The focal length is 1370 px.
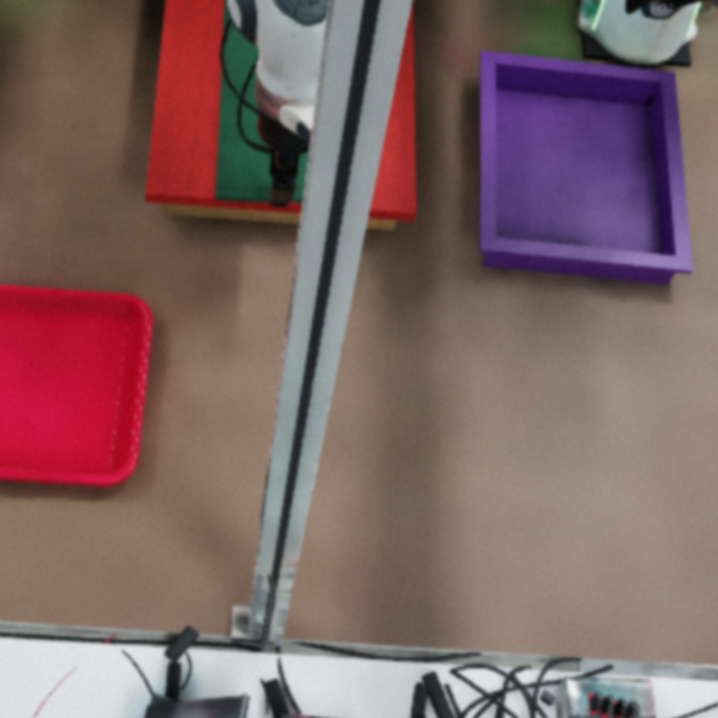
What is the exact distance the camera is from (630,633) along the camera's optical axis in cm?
165.7

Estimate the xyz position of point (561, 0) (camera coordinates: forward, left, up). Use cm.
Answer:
(215.7, -31.9, 56.5)

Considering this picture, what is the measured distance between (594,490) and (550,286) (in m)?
0.306

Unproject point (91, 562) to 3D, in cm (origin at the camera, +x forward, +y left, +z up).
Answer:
(162.5, 31.7, -24.1)

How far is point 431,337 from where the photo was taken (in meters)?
1.828

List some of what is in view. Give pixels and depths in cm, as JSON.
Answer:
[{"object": "tub", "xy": [580, 146], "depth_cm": 201.1}]

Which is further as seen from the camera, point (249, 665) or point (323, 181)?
point (249, 665)

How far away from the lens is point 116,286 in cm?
181.3

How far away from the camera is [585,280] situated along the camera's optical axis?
190.1 cm

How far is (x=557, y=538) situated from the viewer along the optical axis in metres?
1.707

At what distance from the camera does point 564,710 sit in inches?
62.73

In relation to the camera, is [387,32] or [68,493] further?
[68,493]

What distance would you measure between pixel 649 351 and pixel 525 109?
0.429 metres

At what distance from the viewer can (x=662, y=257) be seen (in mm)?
1859

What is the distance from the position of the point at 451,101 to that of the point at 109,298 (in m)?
0.609

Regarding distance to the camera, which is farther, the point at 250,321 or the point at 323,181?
the point at 250,321

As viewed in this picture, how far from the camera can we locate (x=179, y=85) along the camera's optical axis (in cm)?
189.5

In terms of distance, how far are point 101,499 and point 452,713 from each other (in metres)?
0.490
